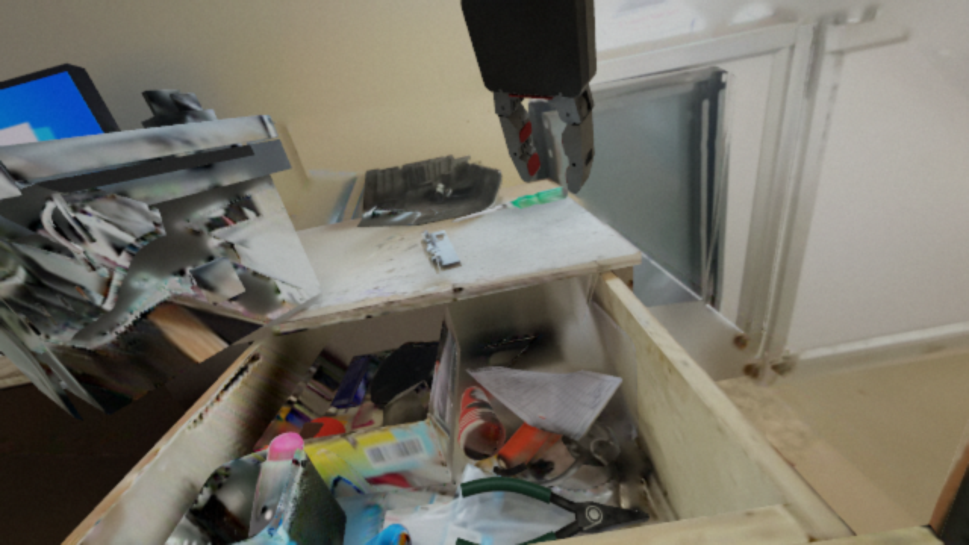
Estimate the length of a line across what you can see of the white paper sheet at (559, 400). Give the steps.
True size ≈ 14.1 cm
Endpoints: (481, 385), (602, 409)
Apparent size = √((602 − 481)² + (409 − 385)²) = 123 px
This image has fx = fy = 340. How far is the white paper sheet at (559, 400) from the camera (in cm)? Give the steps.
Depth = focal length × true size ÷ apparent size = 340 × 14.1 ÷ 123 = 39.0 cm
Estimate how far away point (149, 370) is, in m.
0.285
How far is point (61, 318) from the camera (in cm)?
24.1
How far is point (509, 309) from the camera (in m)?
0.559
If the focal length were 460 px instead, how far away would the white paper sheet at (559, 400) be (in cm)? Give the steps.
Depth = focal length × true size ÷ apparent size = 460 × 14.1 ÷ 123 = 52.7 cm
